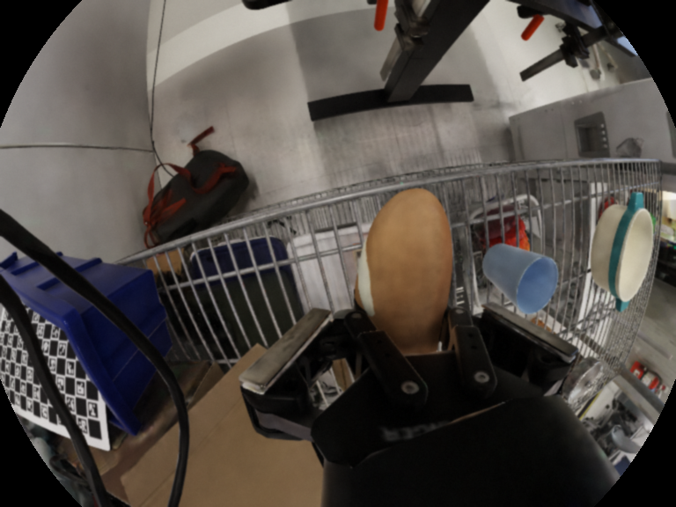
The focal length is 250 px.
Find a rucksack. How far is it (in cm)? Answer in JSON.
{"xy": [190, 192], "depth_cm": 70.4}
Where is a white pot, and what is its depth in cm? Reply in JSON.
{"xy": [614, 236], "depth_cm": 15.8}
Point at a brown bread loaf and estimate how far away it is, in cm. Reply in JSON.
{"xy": [400, 281], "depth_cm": 11.7}
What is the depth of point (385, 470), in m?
0.032
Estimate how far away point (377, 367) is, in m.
0.078
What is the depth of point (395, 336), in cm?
11.9
